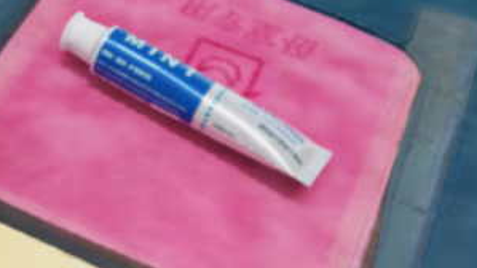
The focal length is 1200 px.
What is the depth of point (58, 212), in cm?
74.5
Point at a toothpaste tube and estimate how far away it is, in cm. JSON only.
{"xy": [216, 102], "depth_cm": 79.1}
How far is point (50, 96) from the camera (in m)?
0.818
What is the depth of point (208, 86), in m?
0.799
